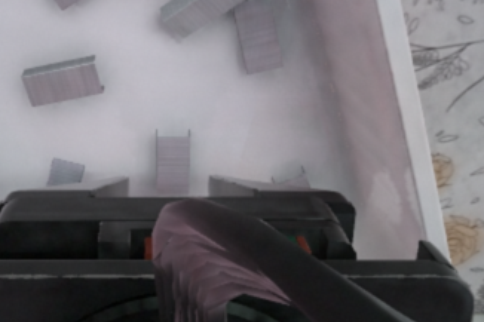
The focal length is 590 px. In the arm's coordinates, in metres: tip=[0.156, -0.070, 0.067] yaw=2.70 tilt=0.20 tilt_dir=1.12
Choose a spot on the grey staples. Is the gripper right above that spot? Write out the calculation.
Grey staples: pixel (172, 177)
Where the gripper would land: (168, 160)
Gap right in the image ~ 0.002 m
Gap up in the image ~ -0.008 m
Image right, in the arm's axes = (cos(yaw), sin(yaw)) = (cos(2.70), sin(2.70)) = (-0.904, 0.427)
Image up, in the arm's axes = (-sin(yaw), cos(yaw)) = (-0.427, -0.904)
Move = gap right * image right + gap up * image up = 0.002 * (-0.904, 0.427) + (-0.008) * (-0.427, -0.904) = (0.002, 0.008) m
New position = tip + move = (0.156, -0.070) + (0.002, 0.008) = (0.158, -0.062) m
Distance to move = sqrt(0.002**2 + 0.008**2) = 0.008 m
Lined up (within 0.02 m)? 0.008 < 0.02, so yes
